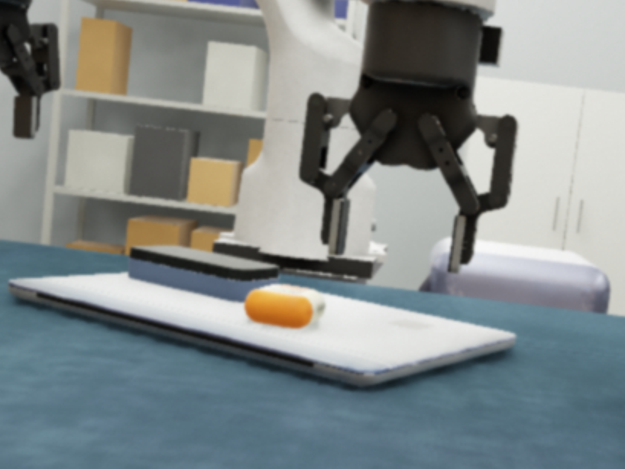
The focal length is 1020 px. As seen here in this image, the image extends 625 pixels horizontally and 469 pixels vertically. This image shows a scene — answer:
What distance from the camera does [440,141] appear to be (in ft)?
2.106

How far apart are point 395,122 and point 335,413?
21.4cm

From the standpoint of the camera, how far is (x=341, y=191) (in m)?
0.666

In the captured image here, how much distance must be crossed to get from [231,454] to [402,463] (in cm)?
7.4

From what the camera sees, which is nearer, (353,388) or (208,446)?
(208,446)

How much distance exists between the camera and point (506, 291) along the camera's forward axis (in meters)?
1.148

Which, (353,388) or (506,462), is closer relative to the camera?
(506,462)

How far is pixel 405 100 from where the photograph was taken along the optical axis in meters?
0.652

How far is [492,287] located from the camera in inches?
45.25

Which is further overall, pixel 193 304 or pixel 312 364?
pixel 193 304

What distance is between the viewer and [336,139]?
107.0 cm

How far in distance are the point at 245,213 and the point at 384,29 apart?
1.646ft

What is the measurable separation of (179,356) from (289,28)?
0.550 metres

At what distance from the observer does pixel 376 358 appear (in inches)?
23.10

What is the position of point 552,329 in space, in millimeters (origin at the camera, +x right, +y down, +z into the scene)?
(202, 80, 850)

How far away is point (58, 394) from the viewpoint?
0.493 metres

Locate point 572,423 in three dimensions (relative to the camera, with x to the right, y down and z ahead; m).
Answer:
(0.139, 0.101, 0.537)
